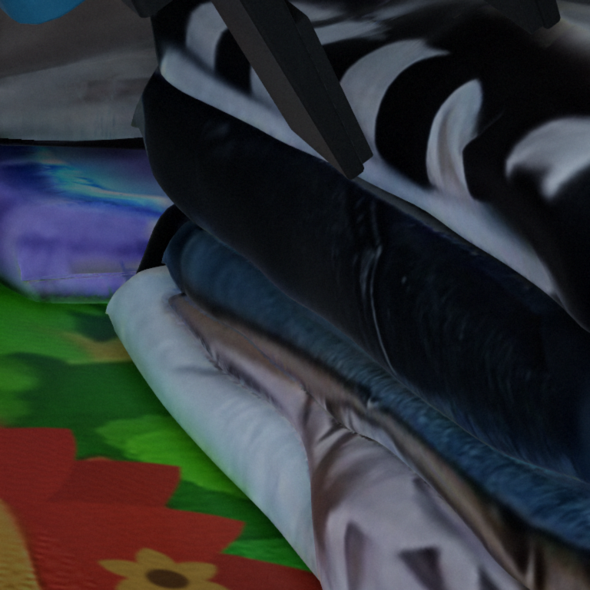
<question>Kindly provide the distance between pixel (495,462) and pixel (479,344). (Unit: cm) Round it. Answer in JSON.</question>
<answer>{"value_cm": 3}</answer>
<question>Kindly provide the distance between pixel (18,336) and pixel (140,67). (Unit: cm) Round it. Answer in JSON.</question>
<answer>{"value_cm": 11}</answer>
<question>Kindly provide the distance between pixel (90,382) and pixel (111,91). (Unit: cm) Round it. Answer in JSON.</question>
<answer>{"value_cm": 12}</answer>
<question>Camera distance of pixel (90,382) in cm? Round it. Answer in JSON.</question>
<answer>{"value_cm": 64}</answer>
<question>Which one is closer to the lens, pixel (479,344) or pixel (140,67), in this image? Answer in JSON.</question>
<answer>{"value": "pixel (479,344)"}</answer>
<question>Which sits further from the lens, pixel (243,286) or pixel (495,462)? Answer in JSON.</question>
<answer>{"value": "pixel (243,286)"}</answer>
